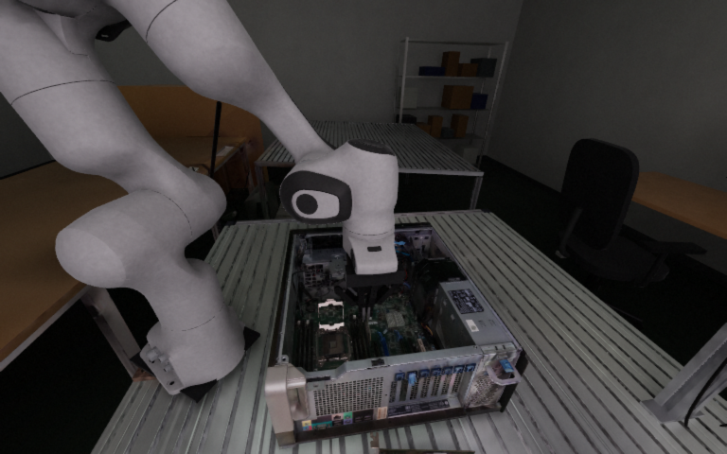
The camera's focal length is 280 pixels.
**Question:** depth from camera for the point at 173,255
Use cm.
**Answer:** 41.5 centimeters.

**Question:** Estimate how far from the lens the point at 21,299 is. Use cm.
**Answer:** 86.4 centimeters.

**Question:** how far away is the point at 57,226 from the point at 21,299
Use cm.
**Answer:** 55.8 centimeters.

**Question:** Given the point at 682,391 and the point at 57,226, return the one closer to the camera.
**Answer:** The point at 682,391.

**Question:** the depth at the point at 128,141? Use cm.
**Answer:** 37.5 centimeters.

**Question:** How long would a straight line from the point at 173,255 to the point at 221,255 be? Use cm.
**Answer:** 58.7 centimeters.

**Question:** From the camera, how far is the point at 488,403? Use cm.
**Answer:** 52.7 centimeters.

**Question:** Estimate the distance between the camera and the point at 221,255. Use cm.
**Answer:** 96.1 centimeters.

